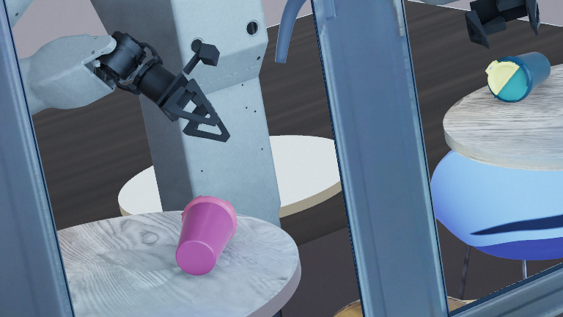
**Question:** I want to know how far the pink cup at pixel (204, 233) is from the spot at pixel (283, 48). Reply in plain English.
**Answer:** As the crow flies, the pink cup at pixel (204, 233) to the spot at pixel (283, 48) is 0.45 m.

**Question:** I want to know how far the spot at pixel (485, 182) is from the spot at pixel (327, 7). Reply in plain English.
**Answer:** As the crow flies, the spot at pixel (485, 182) to the spot at pixel (327, 7) is 1.99 m.

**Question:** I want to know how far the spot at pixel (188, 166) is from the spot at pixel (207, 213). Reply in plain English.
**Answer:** As the crow flies, the spot at pixel (188, 166) to the spot at pixel (207, 213) is 0.56 m.

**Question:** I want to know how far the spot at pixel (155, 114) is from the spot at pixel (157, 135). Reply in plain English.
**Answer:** As the crow flies, the spot at pixel (155, 114) to the spot at pixel (157, 135) is 0.04 m.

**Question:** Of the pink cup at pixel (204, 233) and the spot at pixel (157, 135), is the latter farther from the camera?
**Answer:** yes

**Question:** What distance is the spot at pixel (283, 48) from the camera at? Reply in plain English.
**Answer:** From the lens, the spot at pixel (283, 48) is about 2.21 m away.

